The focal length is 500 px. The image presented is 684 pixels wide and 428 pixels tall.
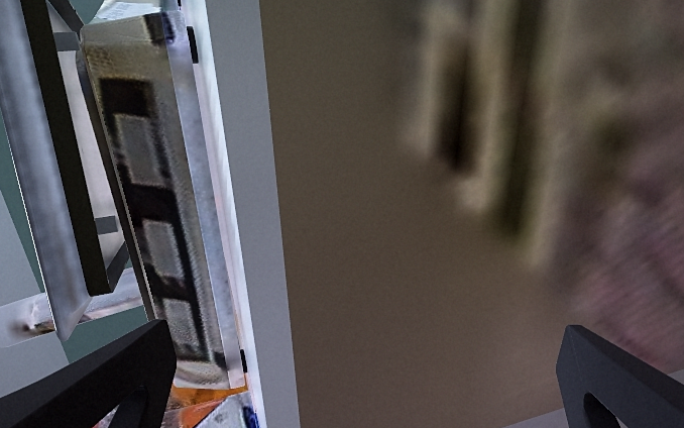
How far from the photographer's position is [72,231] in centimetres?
30.8

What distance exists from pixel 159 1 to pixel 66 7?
15.9cm

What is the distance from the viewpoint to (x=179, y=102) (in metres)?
0.359

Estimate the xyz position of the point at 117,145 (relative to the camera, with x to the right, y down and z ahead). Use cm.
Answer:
(-16.6, -5.0, 37.7)

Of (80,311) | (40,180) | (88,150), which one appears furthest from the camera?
(88,150)

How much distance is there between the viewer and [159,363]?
109 millimetres

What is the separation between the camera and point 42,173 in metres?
0.296

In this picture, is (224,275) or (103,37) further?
(224,275)

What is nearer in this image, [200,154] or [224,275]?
[200,154]

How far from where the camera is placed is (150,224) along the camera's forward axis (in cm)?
41.0

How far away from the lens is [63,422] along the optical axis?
0.077 meters

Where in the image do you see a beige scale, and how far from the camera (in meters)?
[171, 211], 0.403 meters

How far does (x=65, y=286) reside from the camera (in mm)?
304

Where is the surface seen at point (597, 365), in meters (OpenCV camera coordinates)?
(0.049, 0.029, 0.092)

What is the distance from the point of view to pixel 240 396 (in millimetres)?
487

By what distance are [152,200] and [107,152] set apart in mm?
48

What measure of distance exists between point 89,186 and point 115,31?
0.118m

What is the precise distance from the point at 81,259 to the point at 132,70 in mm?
133
